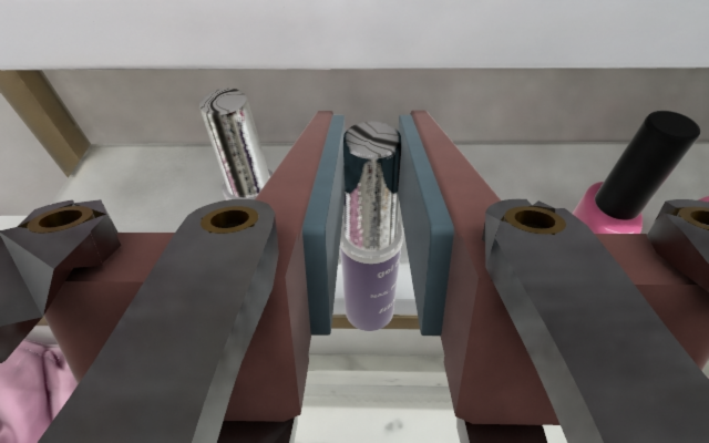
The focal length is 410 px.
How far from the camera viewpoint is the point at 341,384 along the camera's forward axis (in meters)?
0.539

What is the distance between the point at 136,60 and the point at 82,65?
1.3 cm

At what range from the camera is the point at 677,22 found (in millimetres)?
81

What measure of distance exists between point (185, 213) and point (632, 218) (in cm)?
20.4

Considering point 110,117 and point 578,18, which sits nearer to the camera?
point 578,18

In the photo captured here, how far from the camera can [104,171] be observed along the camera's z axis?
23.8cm

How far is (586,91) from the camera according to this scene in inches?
8.59

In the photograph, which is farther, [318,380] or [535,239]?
[318,380]

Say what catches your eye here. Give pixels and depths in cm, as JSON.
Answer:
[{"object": "purple bottle", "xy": [373, 304], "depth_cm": 14.2}]

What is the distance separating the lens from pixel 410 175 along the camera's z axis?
0.078 meters

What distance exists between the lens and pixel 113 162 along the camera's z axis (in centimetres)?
24.2

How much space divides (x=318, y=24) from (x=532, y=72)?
0.165 meters

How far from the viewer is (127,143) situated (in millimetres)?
253

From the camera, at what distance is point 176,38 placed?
0.283 ft

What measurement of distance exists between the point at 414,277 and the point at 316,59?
0.052m

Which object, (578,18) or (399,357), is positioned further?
(399,357)

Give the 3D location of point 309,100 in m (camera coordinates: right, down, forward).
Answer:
(-0.025, -0.067, 0.226)

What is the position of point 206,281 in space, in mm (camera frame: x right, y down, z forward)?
(-12, 5, 34)
